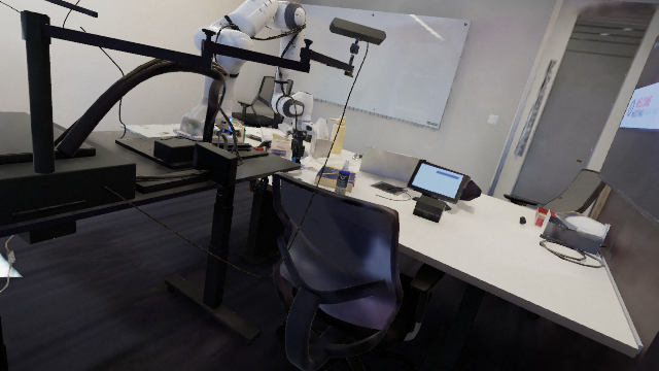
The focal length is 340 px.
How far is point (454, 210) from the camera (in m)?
1.706
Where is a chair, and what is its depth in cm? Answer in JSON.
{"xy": [325, 255], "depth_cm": 115.2}
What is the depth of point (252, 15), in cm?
125.0
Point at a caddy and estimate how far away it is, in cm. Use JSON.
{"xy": [558, 228], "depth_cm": 156.0}
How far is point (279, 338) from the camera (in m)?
1.668
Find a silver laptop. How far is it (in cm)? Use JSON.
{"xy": [397, 163], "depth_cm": 192.4}
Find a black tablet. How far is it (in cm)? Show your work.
Position in the image: (428, 172)
Edges: (413, 174), (463, 191)
Apparent span = sqrt((463 - 413)^2 + (191 - 174)^2) = 53 px
Physical span ≈ 25.8 cm
Depth = focal length * physical span / apparent span = 340 * 25.8 / 53 = 165.5 cm
